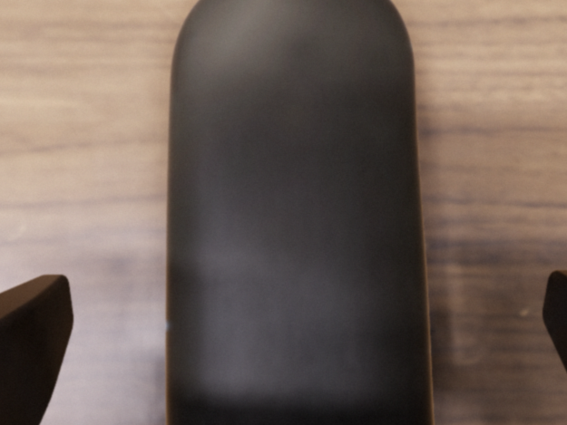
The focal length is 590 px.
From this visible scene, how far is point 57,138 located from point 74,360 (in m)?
0.063

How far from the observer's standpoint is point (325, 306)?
5.14 inches

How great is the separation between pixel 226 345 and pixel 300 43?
73 mm

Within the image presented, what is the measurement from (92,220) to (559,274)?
0.399 ft

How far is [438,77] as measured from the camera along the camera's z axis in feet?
0.579

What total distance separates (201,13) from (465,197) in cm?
8.9

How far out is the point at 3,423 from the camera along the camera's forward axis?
0.082 m

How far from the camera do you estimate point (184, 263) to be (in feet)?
0.437

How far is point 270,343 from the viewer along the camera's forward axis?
0.422 feet

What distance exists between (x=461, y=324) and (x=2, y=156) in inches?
5.49

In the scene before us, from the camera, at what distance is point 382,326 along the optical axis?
5.18 inches

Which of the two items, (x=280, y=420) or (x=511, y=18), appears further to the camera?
(x=511, y=18)

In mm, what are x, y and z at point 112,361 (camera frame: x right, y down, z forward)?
(-47, 41, 163)

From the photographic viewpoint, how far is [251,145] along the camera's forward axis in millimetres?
136

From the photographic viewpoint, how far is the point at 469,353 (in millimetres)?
165

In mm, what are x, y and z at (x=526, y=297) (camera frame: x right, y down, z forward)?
(69, 24, 168)

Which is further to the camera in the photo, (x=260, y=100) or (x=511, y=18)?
(x=511, y=18)

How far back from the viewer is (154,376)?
0.163 m

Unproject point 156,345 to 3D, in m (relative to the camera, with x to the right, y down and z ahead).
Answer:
(-0.035, 0.037, 0.164)

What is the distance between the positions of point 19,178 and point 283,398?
10.0cm

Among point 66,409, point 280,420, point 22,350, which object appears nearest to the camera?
point 22,350

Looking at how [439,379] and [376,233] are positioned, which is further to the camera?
[439,379]

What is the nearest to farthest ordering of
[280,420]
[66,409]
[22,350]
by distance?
[22,350]
[280,420]
[66,409]
